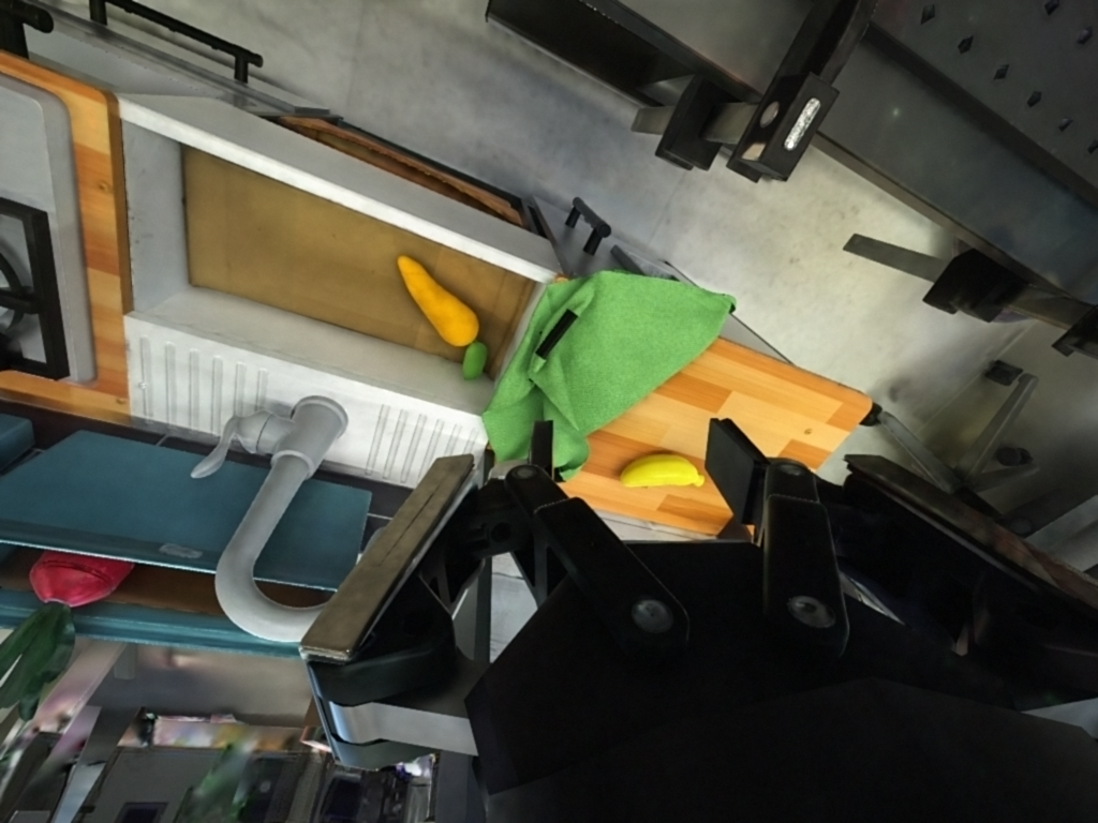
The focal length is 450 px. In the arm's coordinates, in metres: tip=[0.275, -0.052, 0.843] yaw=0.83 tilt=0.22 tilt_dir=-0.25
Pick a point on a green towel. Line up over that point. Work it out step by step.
Green towel: pixel (598, 344)
Where the gripper would land: (520, 183)
Offset right in the picture ≈ 0.039 m
Offset up in the picture ≈ -0.072 m
Picture right, in the arm's axes = (cos(yaw), sin(yaw)) = (cos(0.83), sin(0.83)) = (0.675, 0.738)
Picture up, in the arm's axes = (-sin(yaw), cos(yaw)) = (-0.738, 0.675)
Move = offset right · picture right + offset up · picture up = 0.039 · (0.675, 0.738) + (-0.072) · (-0.738, 0.675) = (0.079, -0.020) m
New position = tip + move = (0.275, -0.052) + (0.079, -0.020) = (0.354, -0.072) m
Length of the move = √(0.079² + (-0.020)²) = 0.081 m
Lined up already (within 0.02 m)? 0.081 ≥ 0.02, so no
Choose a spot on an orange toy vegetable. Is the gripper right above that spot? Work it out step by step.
Orange toy vegetable: pixel (419, 284)
Where the gripper would land: (520, 183)
Offset right in the picture ≈ -0.128 m
Offset up in the picture ≈ -0.032 m
Picture right, in the arm's axes = (cos(yaw), sin(yaw)) = (cos(0.83), sin(0.83)) = (0.675, 0.738)
Picture up, in the arm's axes = (-sin(yaw), cos(yaw)) = (-0.738, 0.675)
Move = offset right · picture right + offset up · picture up = -0.128 · (0.675, 0.738) + (-0.032) · (-0.738, 0.675) = (-0.063, -0.116) m
New position = tip + move = (0.275, -0.052) + (-0.063, -0.116) = (0.212, -0.168) m
Length of the move = √((-0.063)² + (-0.116)²) = 0.132 m
Lined up (within 0.02 m)? 0.132 ≥ 0.02, so no
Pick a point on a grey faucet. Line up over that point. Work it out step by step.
Grey faucet: pixel (275, 488)
Where the gripper would land: (520, 183)
Offset right in the picture ≈ -0.229 m
Offset up in the picture ≈ -0.128 m
Picture right, in the arm's axes = (cos(yaw), sin(yaw)) = (cos(0.83), sin(0.83)) = (0.675, 0.738)
Picture up, in the arm's axes = (-sin(yaw), cos(yaw)) = (-0.738, 0.675)
Move = offset right · picture right + offset up · picture up = -0.229 · (0.675, 0.738) + (-0.128) · (-0.738, 0.675) = (-0.060, -0.255) m
New position = tip + move = (0.275, -0.052) + (-0.060, -0.255) = (0.215, -0.307) m
Length of the move = √((-0.060)² + (-0.255)²) = 0.262 m
Lined up already (within 0.02 m)? 0.262 ≥ 0.02, so no
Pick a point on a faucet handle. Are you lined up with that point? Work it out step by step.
Faucet handle: pixel (250, 438)
Where the gripper would land: (520, 183)
Offset right in the picture ≈ -0.265 m
Offset up in the picture ≈ -0.116 m
Picture right, in the arm's axes = (cos(yaw), sin(yaw)) = (cos(0.83), sin(0.83)) = (0.675, 0.738)
Picture up, in the arm's axes = (-sin(yaw), cos(yaw)) = (-0.738, 0.675)
Move = offset right · picture right + offset up · picture up = -0.265 · (0.675, 0.738) + (-0.116) · (-0.738, 0.675) = (-0.093, -0.274) m
New position = tip + move = (0.275, -0.052) + (-0.093, -0.274) = (0.182, -0.326) m
Length of the move = √((-0.093)² + (-0.274)²) = 0.289 m
Lined up (within 0.02 m)? 0.289 ≥ 0.02, so no
